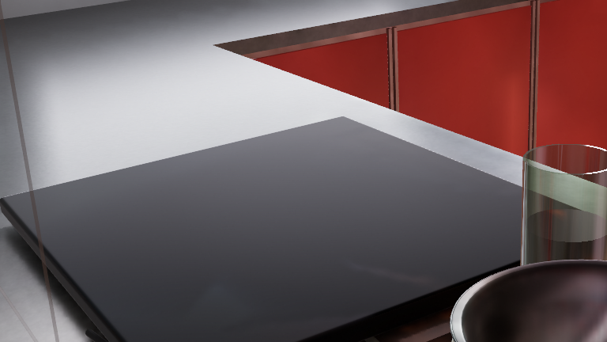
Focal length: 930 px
Operator: What's the camera depth reading for the spot at pixel column 579, row 142 (feet)? Use a full sentence.
Robot: From where the picture was taken, the spot at pixel column 579, row 142 is about 7.6 ft away.
Operator: Which one is closer to the lens, the spot at pixel column 446, row 8 or the spot at pixel column 297, row 198, in this image? Use a full sentence.
Robot: For the spot at pixel column 446, row 8 versus the spot at pixel column 297, row 198, closer to the camera is the spot at pixel column 297, row 198.
Operator: Tell me the distance from the viewpoint to the spot at pixel column 367, row 6. Answer in feet. Use a full sentence.
Robot: The spot at pixel column 367, row 6 appears at a camera distance of 6.5 ft.
Operator: Roughly how far is the spot at pixel column 480, row 55 from the spot at pixel column 522, row 135 in the actual scene (feet)? Use a full sentence.
Robot: The Euclidean distance from the spot at pixel column 480, row 55 to the spot at pixel column 522, row 135 measures 0.8 ft.
Operator: How much distance lies between the spot at pixel column 297, row 198 and the spot at pixel column 106, row 17, point to point (feet)? Use a full sentence.
Robot: The spot at pixel column 106, row 17 lies at a distance from the spot at pixel column 297, row 198 of about 4.2 ft.
